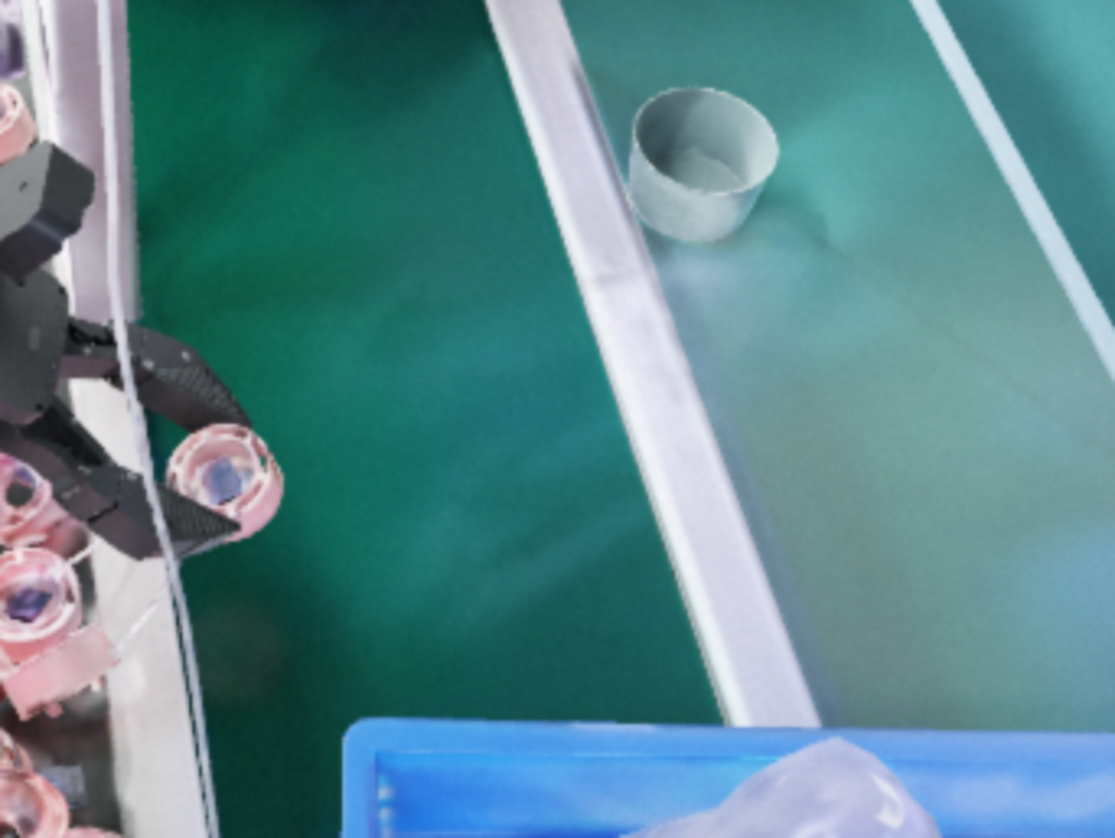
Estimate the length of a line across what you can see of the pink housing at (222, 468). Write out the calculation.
Physical size ≈ 6.1 cm
Edges: (186, 437), (273, 514)
Size in pixels = √((273 - 186)² + (514 - 437)²) = 116 px
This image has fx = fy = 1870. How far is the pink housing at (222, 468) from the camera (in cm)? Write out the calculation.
Depth = focal length · physical size / size in pixels = 1870 · 6.1 / 116 = 98.3 cm
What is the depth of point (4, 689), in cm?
93.9
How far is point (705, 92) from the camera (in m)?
1.232
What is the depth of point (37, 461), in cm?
87.5
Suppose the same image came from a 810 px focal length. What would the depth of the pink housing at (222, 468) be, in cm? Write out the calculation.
Depth = focal length · physical size / size in pixels = 810 · 6.1 / 116 = 42.6 cm
